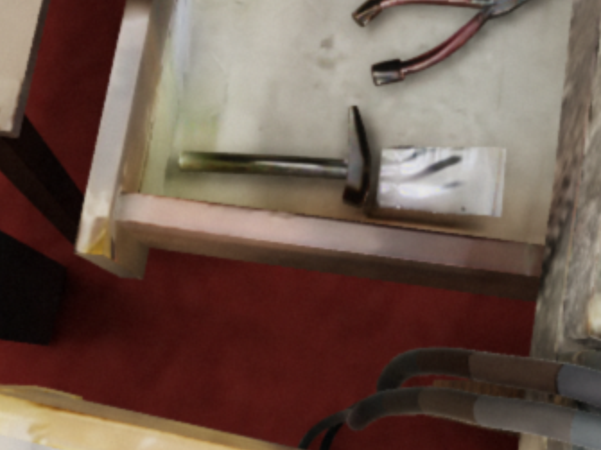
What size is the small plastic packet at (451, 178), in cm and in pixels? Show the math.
Real size ~ 7.7 cm
Edge pixels: (378, 174), (503, 182)
Apparent size = sqrt((503 - 378)**2 + (182 - 174)**2) = 125 px
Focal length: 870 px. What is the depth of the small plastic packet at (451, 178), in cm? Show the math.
Distance from the camera = focal length * real size / apparent size = 870 * 7.7 / 125 = 53.6 cm
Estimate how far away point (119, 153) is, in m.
0.47
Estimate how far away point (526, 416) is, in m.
0.33
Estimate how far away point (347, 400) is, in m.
1.22
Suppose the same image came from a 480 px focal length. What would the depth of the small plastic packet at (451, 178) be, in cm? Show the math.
Distance from the camera = focal length * real size / apparent size = 480 * 7.7 / 125 = 29.6 cm
